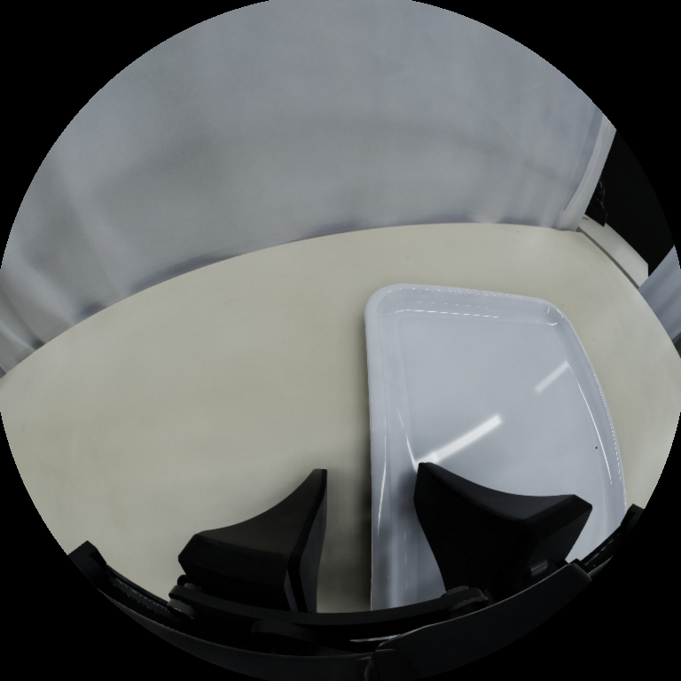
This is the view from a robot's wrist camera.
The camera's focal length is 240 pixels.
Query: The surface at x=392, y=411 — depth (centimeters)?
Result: 11.3 centimetres
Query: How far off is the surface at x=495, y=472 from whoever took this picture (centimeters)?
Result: 9.5 centimetres
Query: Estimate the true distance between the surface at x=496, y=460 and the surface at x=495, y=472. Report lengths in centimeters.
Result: 0.7 centimetres
